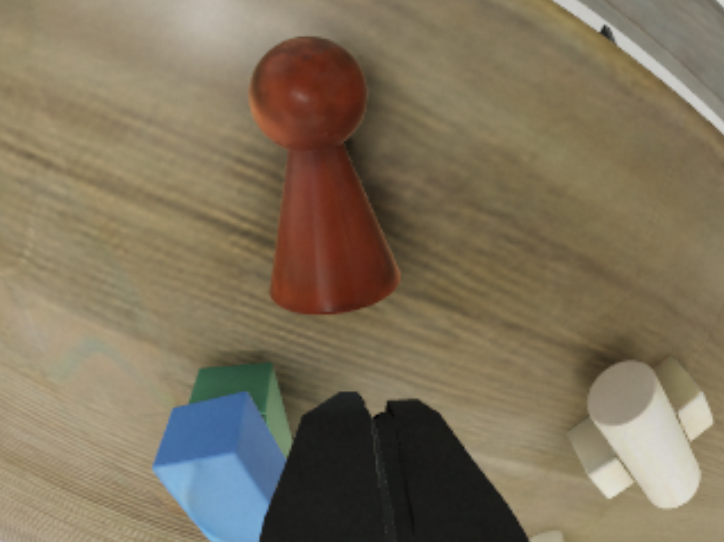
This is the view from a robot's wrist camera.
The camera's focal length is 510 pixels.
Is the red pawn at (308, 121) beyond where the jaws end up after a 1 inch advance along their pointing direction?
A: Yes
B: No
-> A
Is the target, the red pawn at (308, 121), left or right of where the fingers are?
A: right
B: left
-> B
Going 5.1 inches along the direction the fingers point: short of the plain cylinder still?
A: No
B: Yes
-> A
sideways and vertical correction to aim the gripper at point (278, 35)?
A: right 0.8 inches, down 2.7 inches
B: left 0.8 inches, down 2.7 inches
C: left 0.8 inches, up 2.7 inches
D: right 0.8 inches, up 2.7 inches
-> C
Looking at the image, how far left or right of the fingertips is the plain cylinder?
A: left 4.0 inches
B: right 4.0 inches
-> B
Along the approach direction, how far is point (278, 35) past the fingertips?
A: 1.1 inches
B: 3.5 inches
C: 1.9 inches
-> B
